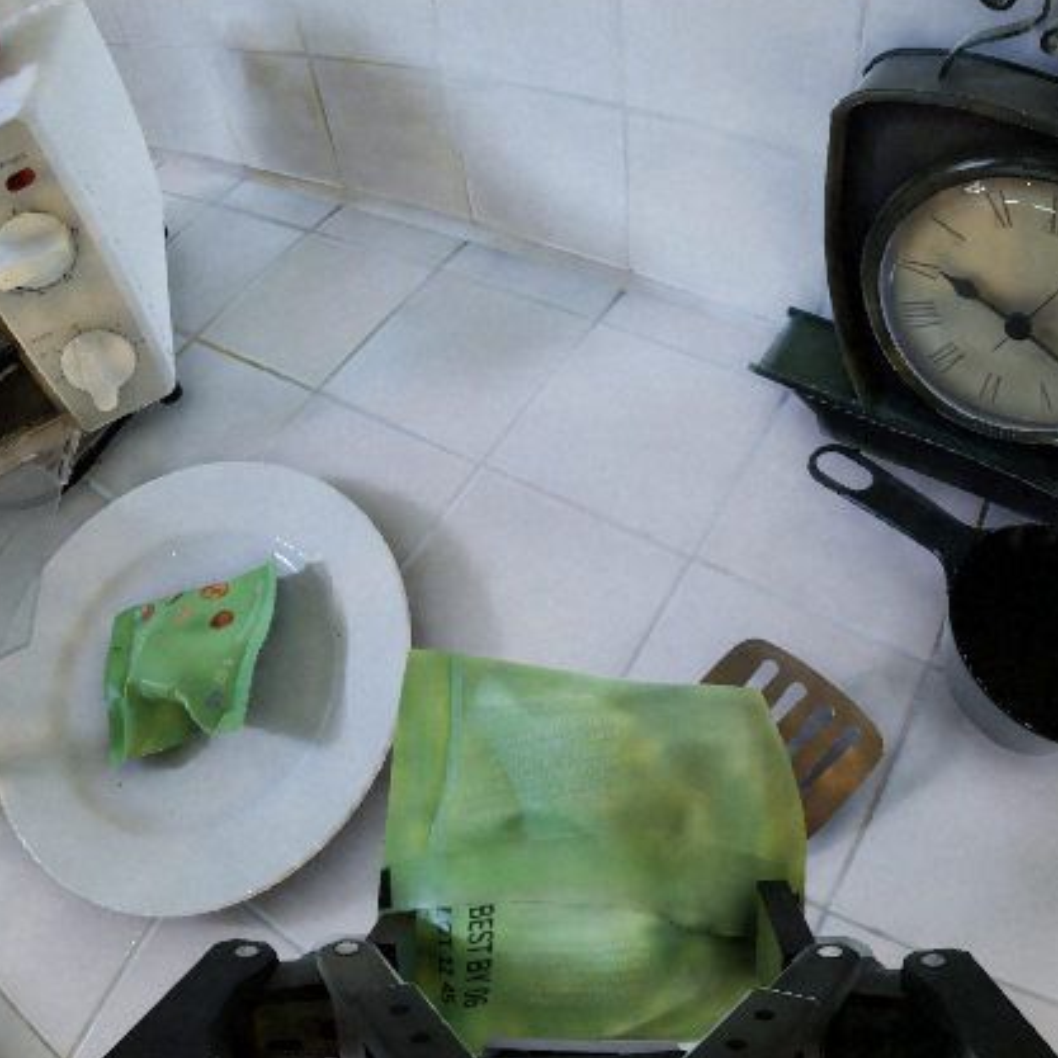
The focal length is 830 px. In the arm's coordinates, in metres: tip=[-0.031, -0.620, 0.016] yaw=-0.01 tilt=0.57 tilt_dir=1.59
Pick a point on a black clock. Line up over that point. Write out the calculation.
Black clock: at (1021, 338)
Where the gripper would land: (612, 941)
Gap right in the picture ≈ 0.159 m
Gap up in the picture ≈ 0.193 m
Picture right, in the arm's axes = (cos(yaw), sin(yaw)) = (cos(-0.01), sin(-0.01)) = (1.000, -0.010)
Picture up, in the arm's axes = (-sin(yaw), cos(yaw)) = (0.010, 1.000)
Move = gap right * picture right + gap up * picture up = 0.159 * (1.000, -0.010) + 0.193 * (0.010, 1.000) = (0.161, 0.191) m
Goal = tip + move = (-0.031, -0.620) + (0.161, 0.191) = (0.130, -0.429) m
Length of the move = sqrt(0.161^2 + 0.191^2) = 0.250 m
Lined up already (within 0.02 m)? 0.250 >= 0.02, so no
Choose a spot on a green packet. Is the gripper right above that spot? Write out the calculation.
Green packet: at (161, 668)
Where the gripper would land: (612, 941)
Gap right in the picture ≈ -0.177 m
Gap up in the picture ≈ 0.086 m
Picture right, in the arm's axes = (cos(yaw), sin(yaw)) = (cos(-0.01), sin(-0.01)) = (1.000, -0.010)
Picture up, in the arm's axes = (-sin(yaw), cos(yaw)) = (0.010, 1.000)
Move = gap right * picture right + gap up * picture up = -0.177 * (1.000, -0.010) + 0.086 * (0.010, 1.000) = (-0.176, 0.088) m
Goal = tip + move = (-0.031, -0.620) + (-0.176, 0.088) = (-0.207, -0.532) m
Length of the move = sqrt((-0.176)^2 + 0.088^2) = 0.197 m
Lined up (within 0.02 m)? 0.197 >= 0.02, so no
